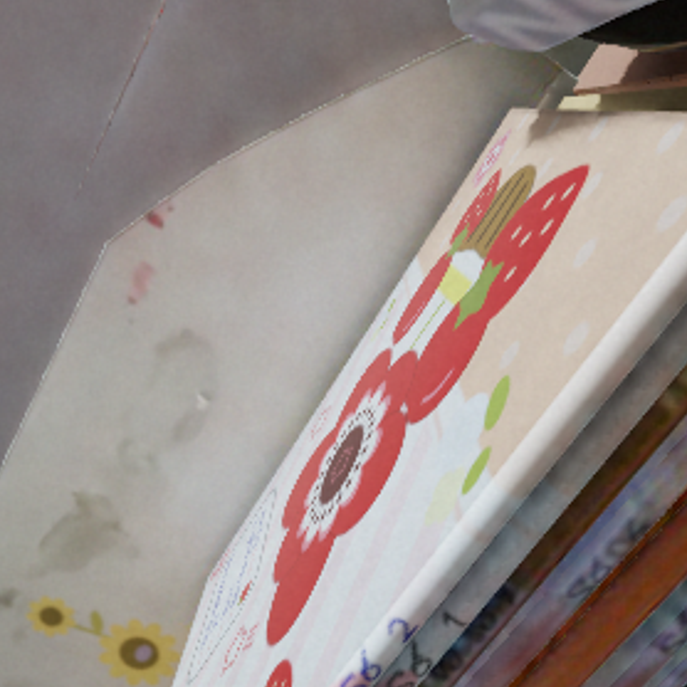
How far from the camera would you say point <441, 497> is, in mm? 108 mm
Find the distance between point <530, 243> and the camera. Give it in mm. 137 mm
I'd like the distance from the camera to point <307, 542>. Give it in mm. 169 mm
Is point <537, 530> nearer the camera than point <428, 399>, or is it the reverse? Point <537, 530>
